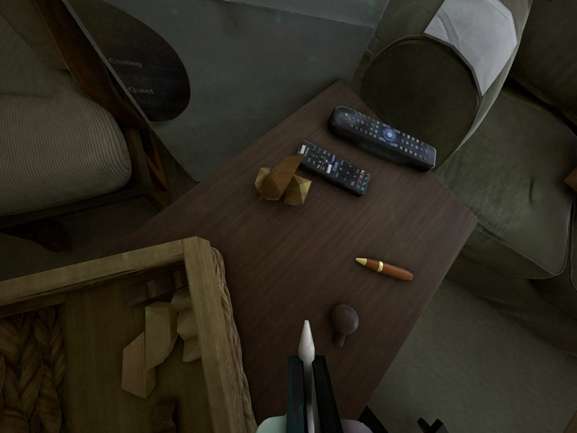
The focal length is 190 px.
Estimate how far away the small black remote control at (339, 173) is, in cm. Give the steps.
True span: about 12.8 cm
Opposite edges: (297, 152), (367, 187)
Span in the image = sqrt((367 - 297)^2 + (187 - 152)^2) = 78 px
Distance from the camera = focal length * true span / span in the image = 190 * 12.8 / 78 = 31.2 cm
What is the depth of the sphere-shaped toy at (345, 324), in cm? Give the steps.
True span: about 4.4 cm
Opposite edges: (345, 304), (345, 337)
Span in the image = 337 - 304 = 33 px
Distance from the camera = focal length * true span / span in the image = 190 * 4.4 / 33 = 25.3 cm
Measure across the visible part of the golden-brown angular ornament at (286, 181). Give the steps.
True span: about 6.8 cm
Opposite edges: (257, 188), (304, 178)
Span in the image = sqrt((304 - 257)^2 + (188 - 178)^2) = 48 px
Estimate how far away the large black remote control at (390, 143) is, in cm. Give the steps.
True span: about 21.4 cm
Opposite edges: (329, 116), (434, 163)
Span in the image = sqrt((434 - 329)^2 + (163 - 116)^2) = 115 px
Distance from the camera = focal length * true span / span in the image = 190 * 21.4 / 115 = 35.4 cm
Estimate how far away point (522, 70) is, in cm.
62.0
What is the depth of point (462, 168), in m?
0.587
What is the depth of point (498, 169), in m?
0.606
